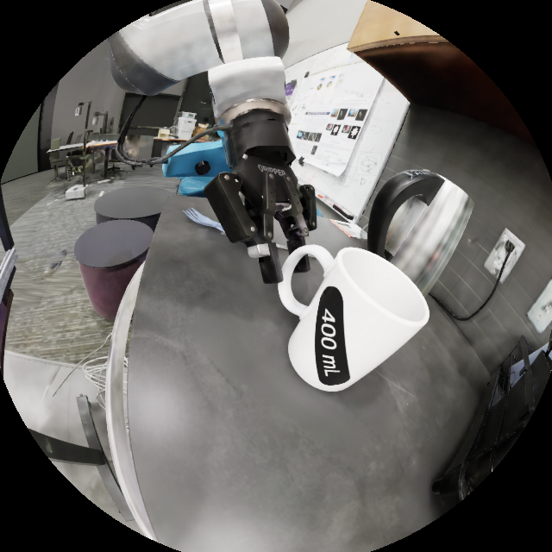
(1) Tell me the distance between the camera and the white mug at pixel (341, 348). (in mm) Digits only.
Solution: 127
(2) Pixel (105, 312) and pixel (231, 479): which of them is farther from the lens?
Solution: pixel (105, 312)
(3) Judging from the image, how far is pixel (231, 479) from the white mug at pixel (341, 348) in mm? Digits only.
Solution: 122
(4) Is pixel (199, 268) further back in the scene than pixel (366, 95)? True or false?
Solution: false
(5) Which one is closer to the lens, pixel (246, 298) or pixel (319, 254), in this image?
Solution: pixel (319, 254)
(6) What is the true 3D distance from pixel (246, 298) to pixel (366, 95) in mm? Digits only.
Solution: 1145
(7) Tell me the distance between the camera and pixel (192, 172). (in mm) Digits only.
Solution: 220
